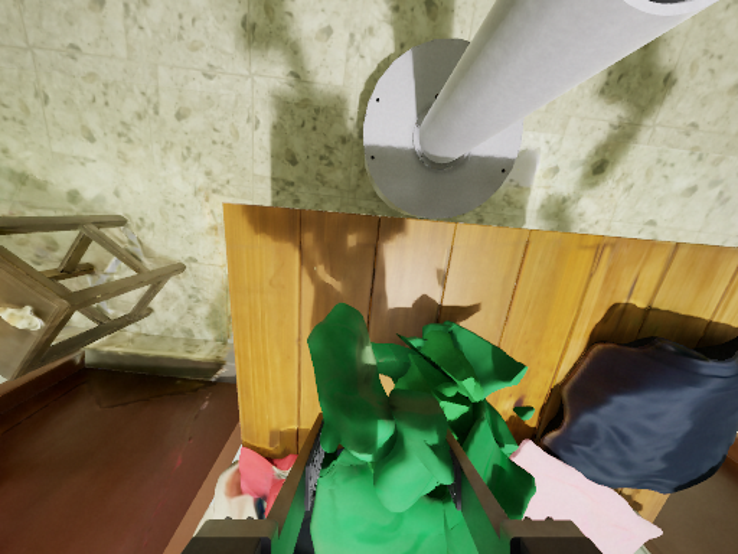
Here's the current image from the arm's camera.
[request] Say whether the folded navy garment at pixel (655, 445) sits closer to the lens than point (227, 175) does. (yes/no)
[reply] Yes
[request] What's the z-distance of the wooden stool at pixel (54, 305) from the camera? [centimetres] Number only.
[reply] 65.3
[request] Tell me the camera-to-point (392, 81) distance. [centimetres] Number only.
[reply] 70.4
